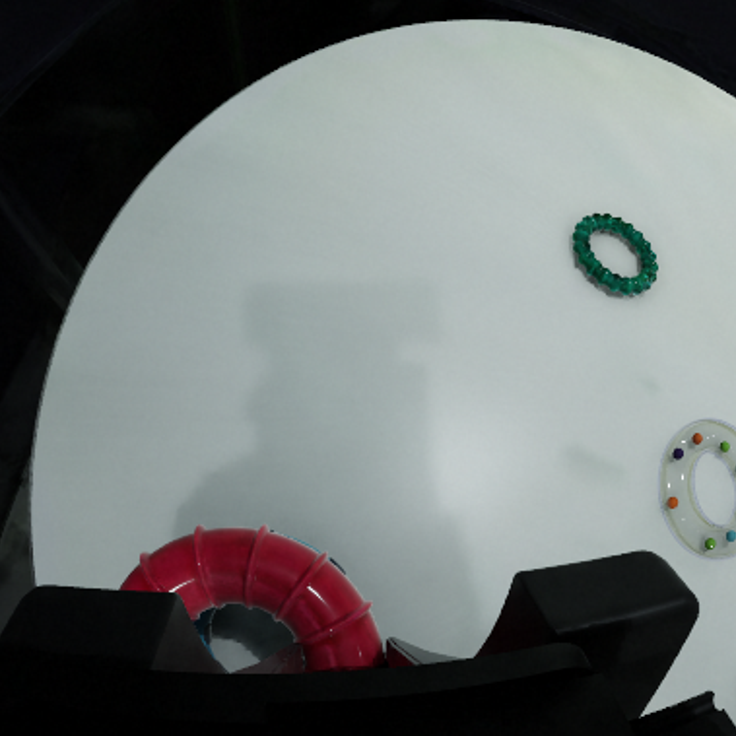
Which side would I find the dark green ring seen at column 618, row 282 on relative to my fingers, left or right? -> Right.
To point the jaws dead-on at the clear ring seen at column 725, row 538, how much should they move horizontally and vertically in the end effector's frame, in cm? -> Right by 20.6 centimetres / down by 1.7 centimetres.
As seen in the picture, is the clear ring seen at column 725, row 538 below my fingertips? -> No.
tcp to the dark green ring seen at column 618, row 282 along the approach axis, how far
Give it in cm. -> About 16.1 centimetres.
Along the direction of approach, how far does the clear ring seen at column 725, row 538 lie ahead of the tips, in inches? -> About 1.7 inches.
